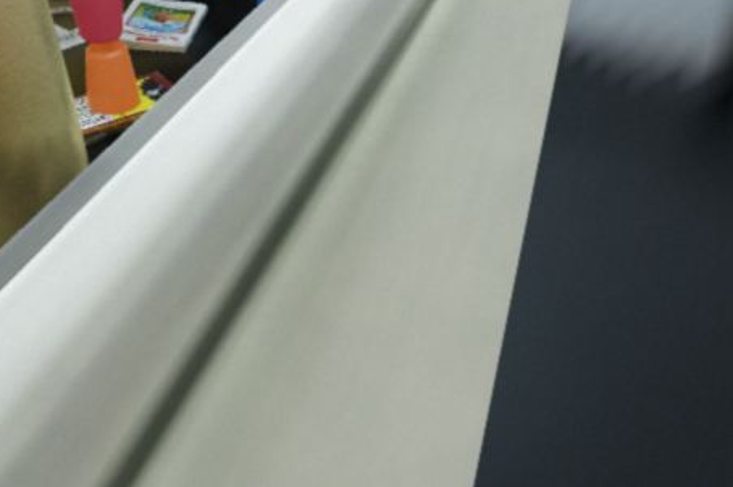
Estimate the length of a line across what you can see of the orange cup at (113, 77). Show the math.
Actual span: about 6.7 cm
Endpoints: (85, 79), (135, 76)
Span in the image = sqrt((135 - 85)^2 + (79 - 76)^2) = 50 px
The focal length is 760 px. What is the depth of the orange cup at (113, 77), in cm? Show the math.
Distance = focal length * actual span / span in the image = 760 * 6.7 / 50 = 101.8 cm
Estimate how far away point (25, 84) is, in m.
0.364
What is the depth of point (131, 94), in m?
1.063
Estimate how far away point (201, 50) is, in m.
1.299
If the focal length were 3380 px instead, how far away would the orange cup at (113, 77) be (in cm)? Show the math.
Distance = focal length * actual span / span in the image = 3380 * 6.7 / 50 = 452.9 cm
